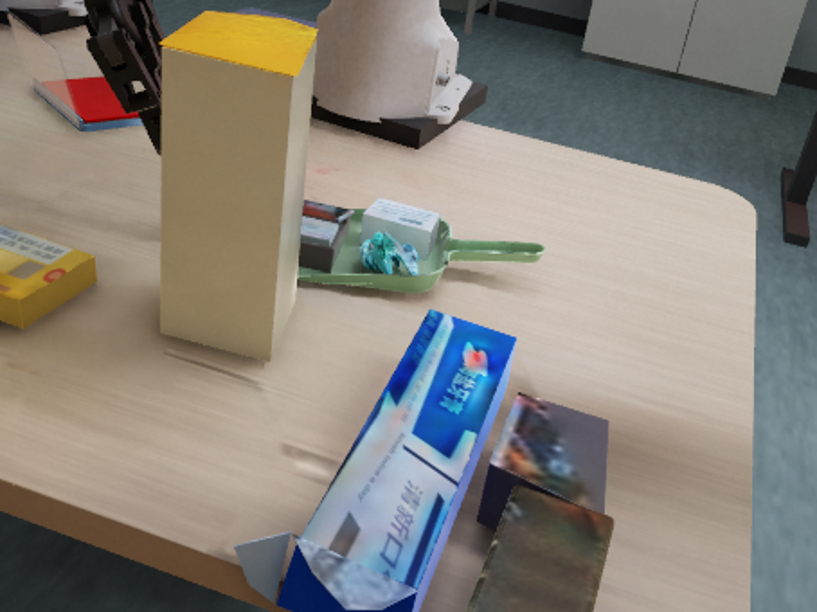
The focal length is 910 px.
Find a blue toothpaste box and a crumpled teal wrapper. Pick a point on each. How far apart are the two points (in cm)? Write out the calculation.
Blue toothpaste box: at (335, 566), depth ≈ 40.4 cm
Crumpled teal wrapper: at (377, 260), depth ≈ 70.6 cm
Offset in the image plane ≈ 13.8 cm
Depth offset = 70.6 - 40.4 = 30.2 cm
Straight-line distance = √(offset in the image plane² + depth offset²) = √(13.8² + 30.2²) = 33.2 cm
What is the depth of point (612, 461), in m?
0.568
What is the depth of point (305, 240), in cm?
70.0
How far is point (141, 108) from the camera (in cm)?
62.3
